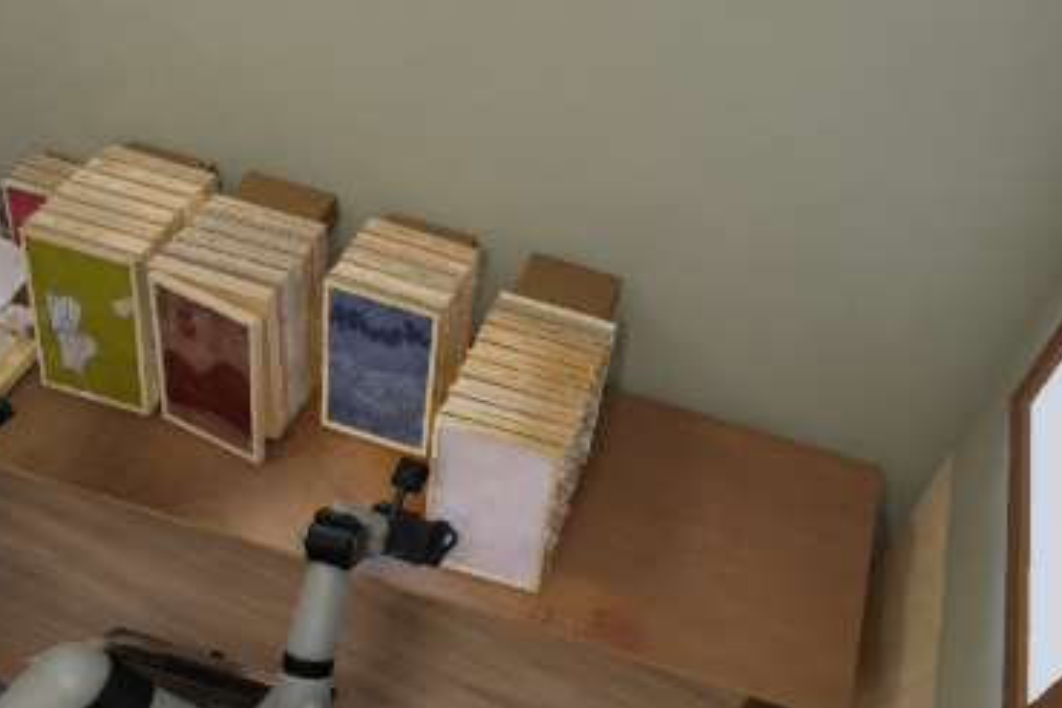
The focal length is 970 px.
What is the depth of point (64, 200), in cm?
167.7
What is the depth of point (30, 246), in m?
1.637
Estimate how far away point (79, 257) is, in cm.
163.0
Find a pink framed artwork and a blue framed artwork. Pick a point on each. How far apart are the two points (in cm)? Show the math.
Pink framed artwork: pixel (482, 496), depth ~ 157.6 cm
Blue framed artwork: pixel (381, 404), depth ~ 176.8 cm
Gap in the image plane ~ 27.0 cm
Depth gap = 176.8 - 157.6 = 19.2 cm
Distance = sqrt(gap in the image plane**2 + depth gap**2) = sqrt(27.0**2 + 19.2**2) = 33.1 cm
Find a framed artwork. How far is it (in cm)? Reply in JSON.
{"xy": [76, 274], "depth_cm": 164.9}
